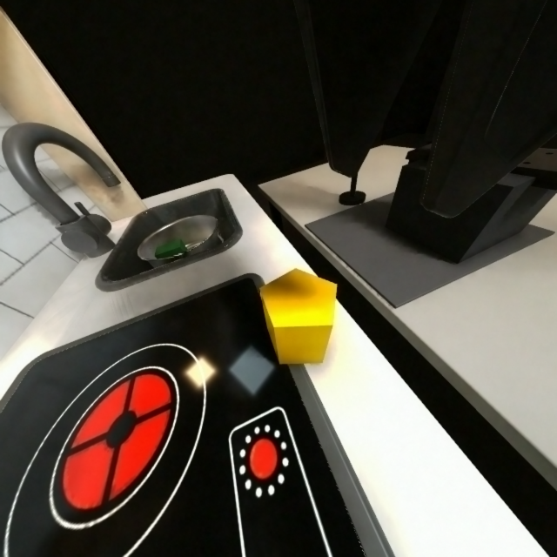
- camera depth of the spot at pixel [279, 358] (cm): 9
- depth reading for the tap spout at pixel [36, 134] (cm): 20
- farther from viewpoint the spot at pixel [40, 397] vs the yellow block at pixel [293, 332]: spot at pixel [40, 397]
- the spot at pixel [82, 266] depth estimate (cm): 24
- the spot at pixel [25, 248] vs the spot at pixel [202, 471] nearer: spot at pixel [202, 471]
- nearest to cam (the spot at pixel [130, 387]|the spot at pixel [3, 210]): spot at pixel [130, 387]
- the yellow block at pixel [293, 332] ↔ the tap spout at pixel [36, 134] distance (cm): 36
